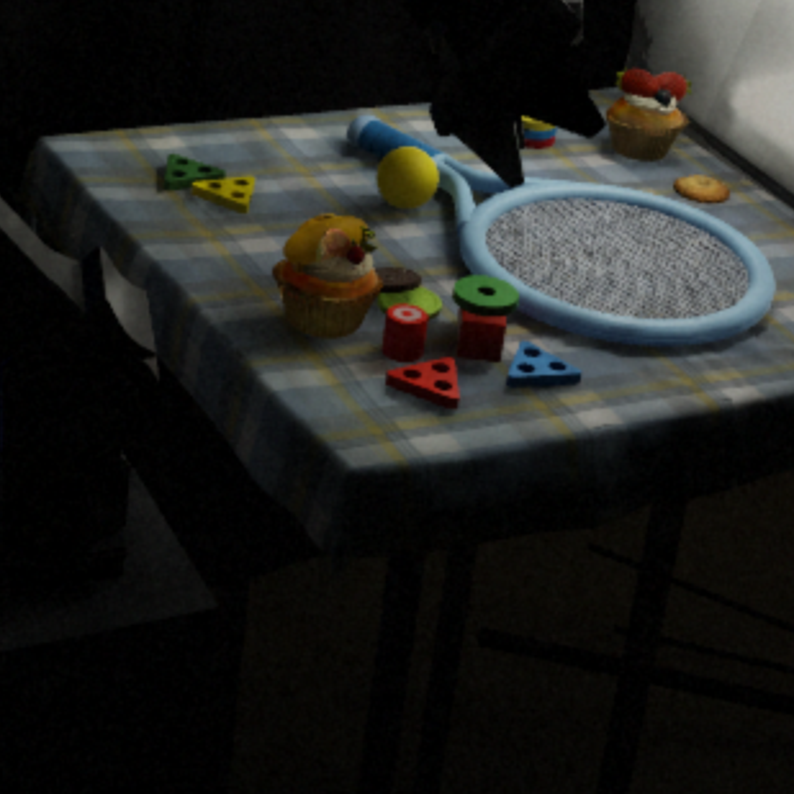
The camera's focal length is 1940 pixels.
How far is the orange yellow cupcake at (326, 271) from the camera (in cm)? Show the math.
Actual size ≈ 8.0 cm
Edge pixels: (318, 216), (336, 336)
Size in the image = √((336 - 318)² + (336 - 216)²) = 121 px
Depth = focal length × actual size / size in the image = 1940 × 8.0 / 121 = 128.3 cm
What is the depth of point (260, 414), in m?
1.217
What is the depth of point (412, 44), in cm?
208.2
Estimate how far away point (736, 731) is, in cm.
211.9
